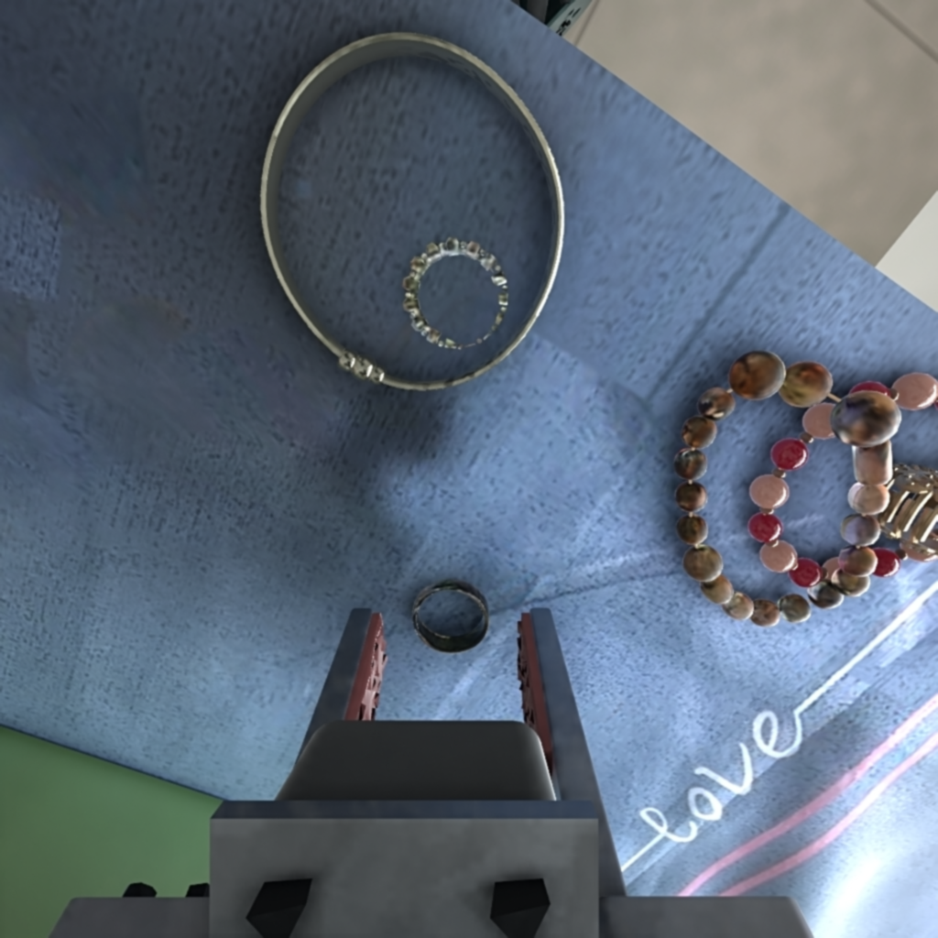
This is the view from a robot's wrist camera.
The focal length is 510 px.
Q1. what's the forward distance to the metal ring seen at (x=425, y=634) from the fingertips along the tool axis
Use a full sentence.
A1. Ignoring sideways offset, the metal ring seen at (x=425, y=634) is ahead of the fingertips along the gripper's axis by 0.8 centimetres.

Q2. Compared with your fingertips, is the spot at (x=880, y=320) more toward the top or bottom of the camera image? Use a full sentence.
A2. The spot at (x=880, y=320) is closer to the top edge than the fingertips.

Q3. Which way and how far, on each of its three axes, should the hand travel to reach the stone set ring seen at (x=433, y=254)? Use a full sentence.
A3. The arm brings its fingertips to the stone set ring seen at (x=433, y=254) by translating the gripper 0.3 centimetres left, 9.1 centimetres up and 0.8 centimetres forward.

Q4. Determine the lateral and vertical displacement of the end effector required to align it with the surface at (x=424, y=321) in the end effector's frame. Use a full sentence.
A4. Centering the claw on the surface at (x=424, y=321) means moving it 0.5 centimetres left and 7.8 centimetres up.

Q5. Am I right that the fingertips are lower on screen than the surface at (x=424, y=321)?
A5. Yes.

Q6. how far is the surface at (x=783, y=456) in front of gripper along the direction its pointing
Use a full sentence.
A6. The approach depth from the fingertips to the surface at (x=783, y=456) is about 0.5 centimetres.

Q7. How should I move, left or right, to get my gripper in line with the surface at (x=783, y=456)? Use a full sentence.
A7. The surface at (x=783, y=456) is positioned to the gripper's right.

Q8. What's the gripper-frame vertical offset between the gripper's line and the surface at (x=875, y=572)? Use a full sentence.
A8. The up/down offset of the surface at (x=875, y=572) from the tool axis, in the gripper frame, is 1.6 centimetres up.

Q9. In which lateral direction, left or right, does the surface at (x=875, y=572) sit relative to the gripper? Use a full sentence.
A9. To center on the surface at (x=875, y=572), the arm must translate right.

